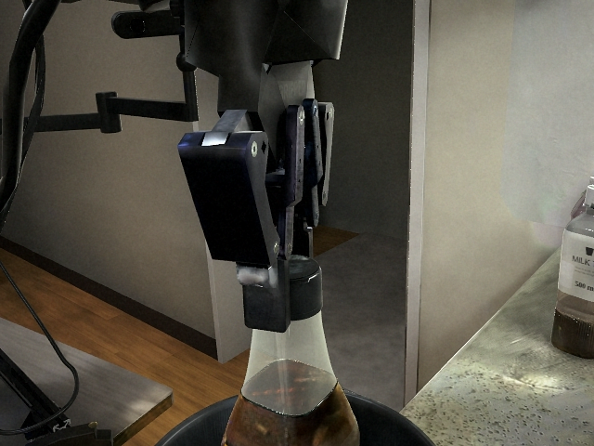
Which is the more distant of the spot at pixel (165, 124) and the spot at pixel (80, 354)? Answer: the spot at pixel (165, 124)
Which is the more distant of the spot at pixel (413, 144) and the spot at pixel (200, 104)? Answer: the spot at pixel (200, 104)
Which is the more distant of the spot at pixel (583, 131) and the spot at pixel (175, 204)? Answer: the spot at pixel (175, 204)
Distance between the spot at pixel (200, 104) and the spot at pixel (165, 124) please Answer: 0.7 ft
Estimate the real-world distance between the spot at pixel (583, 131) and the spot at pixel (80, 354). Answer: 3.4 ft
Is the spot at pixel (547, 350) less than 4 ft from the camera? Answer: yes
